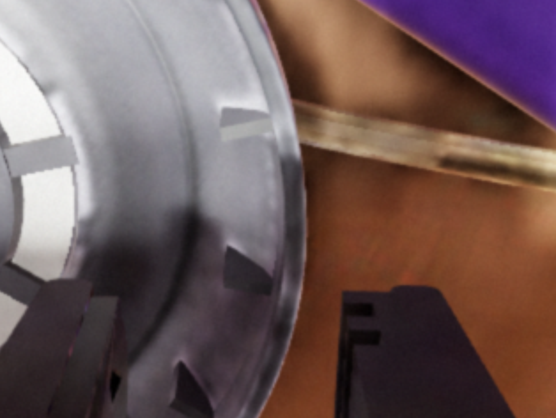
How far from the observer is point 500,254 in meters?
0.118

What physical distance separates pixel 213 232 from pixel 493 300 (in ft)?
0.126

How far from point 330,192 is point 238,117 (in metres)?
0.022

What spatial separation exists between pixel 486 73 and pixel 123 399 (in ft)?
0.177

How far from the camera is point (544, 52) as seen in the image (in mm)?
94

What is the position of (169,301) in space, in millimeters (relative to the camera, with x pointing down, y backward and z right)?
(12, -114, -14)

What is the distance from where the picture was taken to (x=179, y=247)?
0.111 metres

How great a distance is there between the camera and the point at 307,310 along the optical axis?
0.121 metres

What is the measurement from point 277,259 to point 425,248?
0.085 ft

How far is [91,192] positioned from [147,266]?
0.039 feet

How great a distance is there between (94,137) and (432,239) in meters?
0.045

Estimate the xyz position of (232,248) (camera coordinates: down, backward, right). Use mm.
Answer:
(5, -108, -5)

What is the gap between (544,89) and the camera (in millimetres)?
97

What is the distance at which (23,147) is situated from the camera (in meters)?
0.101

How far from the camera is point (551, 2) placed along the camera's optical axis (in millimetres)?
92

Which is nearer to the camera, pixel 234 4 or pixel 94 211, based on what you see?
pixel 234 4

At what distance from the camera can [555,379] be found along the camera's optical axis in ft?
0.409

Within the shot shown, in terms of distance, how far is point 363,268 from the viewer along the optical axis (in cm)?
11.9

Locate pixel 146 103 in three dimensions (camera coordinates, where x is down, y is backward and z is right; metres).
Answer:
(-0.012, -0.103, -0.015)
